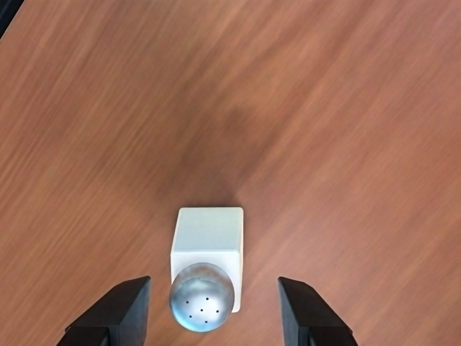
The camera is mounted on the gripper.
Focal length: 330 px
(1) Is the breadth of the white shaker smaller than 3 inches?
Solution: Yes.
